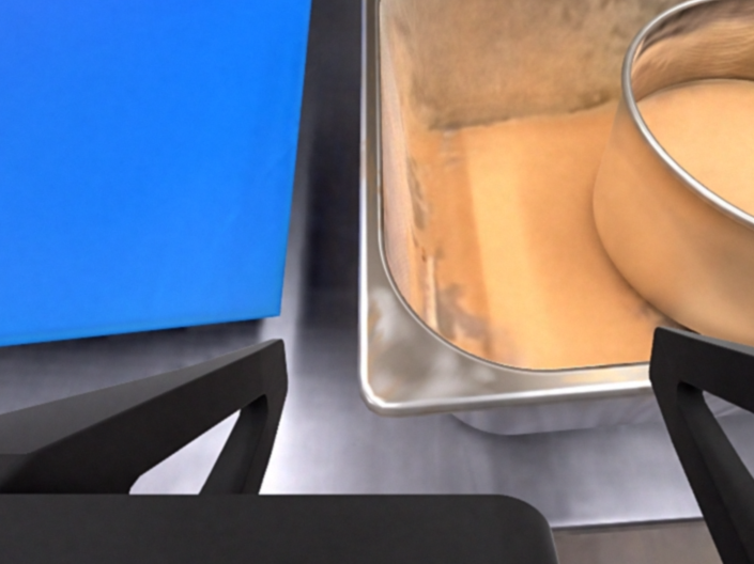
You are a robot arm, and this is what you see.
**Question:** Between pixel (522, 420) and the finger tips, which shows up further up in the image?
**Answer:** In the image, the finger tips appear further up.

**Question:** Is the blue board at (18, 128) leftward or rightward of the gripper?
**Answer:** Left, no doubt.

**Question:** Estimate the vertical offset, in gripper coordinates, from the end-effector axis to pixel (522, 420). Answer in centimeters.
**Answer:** The up/down move of the end effector in its own frame that lines it up with pixel (522, 420) is 11 centimeters down.

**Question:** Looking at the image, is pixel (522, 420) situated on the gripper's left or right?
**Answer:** Confirmed: right.

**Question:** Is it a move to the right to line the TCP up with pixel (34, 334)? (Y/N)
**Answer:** N

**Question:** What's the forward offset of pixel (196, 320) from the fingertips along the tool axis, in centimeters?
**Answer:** About 14 centimeters, forward only.

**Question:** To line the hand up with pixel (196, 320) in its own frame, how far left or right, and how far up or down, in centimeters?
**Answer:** The gripper should go 14 centimeters left and 6 centimeters down.

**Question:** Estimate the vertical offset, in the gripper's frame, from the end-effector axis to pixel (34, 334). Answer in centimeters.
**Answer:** For the arm to point straight at pixel (34, 334), its up/down shift in the gripper frame is 7 centimeters down.

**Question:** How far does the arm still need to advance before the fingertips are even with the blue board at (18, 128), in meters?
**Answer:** 0.26 meters ahead.

